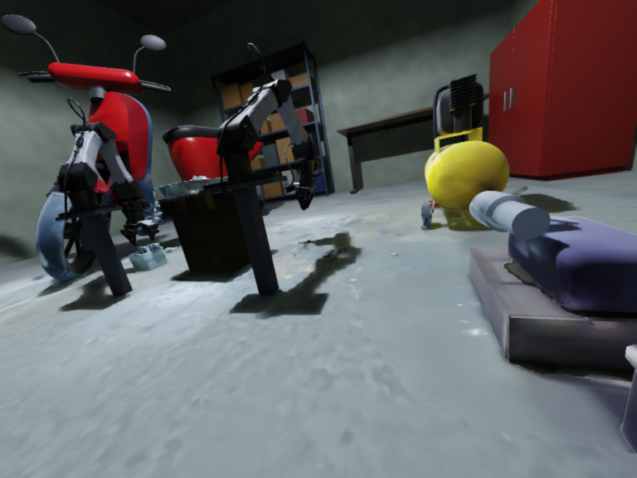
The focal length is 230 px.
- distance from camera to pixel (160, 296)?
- Approx. 30.3 in.
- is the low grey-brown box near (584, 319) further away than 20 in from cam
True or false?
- False.
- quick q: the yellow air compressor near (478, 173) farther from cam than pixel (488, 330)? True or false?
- True.
